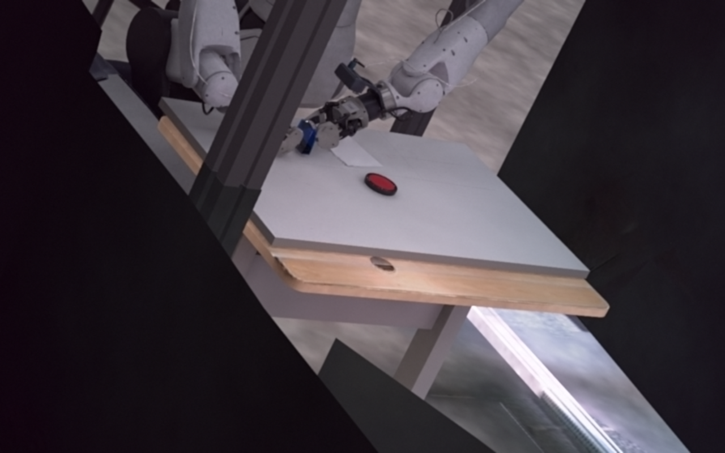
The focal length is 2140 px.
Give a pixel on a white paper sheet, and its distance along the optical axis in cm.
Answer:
[356,156], 435.7 cm

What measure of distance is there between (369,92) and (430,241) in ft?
1.132

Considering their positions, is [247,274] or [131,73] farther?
[131,73]

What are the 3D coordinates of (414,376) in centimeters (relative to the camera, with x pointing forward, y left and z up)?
(455.8, -11.1, -31.9)

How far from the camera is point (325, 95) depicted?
456.7cm

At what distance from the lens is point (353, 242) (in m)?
3.986

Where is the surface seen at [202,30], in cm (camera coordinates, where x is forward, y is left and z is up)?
(397.9, 29.7, 36.3)

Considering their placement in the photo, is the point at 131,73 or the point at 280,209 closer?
the point at 280,209

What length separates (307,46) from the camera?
276.1 cm

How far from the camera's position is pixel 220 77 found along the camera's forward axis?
3.974m

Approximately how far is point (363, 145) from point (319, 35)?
5.521ft

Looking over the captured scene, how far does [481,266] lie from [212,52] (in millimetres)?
672

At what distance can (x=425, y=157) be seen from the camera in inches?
178.14

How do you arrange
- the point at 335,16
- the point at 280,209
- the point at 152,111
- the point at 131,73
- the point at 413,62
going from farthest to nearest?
the point at 131,73, the point at 152,111, the point at 413,62, the point at 280,209, the point at 335,16

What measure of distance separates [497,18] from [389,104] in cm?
33.0

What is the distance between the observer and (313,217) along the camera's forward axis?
4008 millimetres

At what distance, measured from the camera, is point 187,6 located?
399.6cm

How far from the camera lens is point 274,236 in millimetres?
3861
